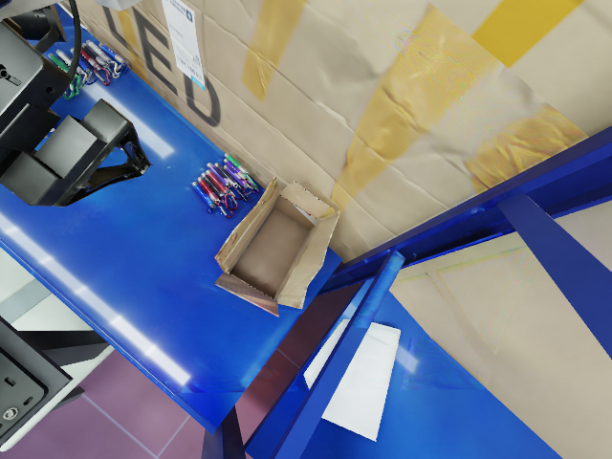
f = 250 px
Does the open brown cardboard box at pixel 285,256 fall at a range of less than 100cm from the camera? -> Yes
Does the point at 450,194 fall at a range of less than 10cm from the camera? -> No
Does the point at 432,334 fall at a range of less than 120cm from the camera? -> Yes
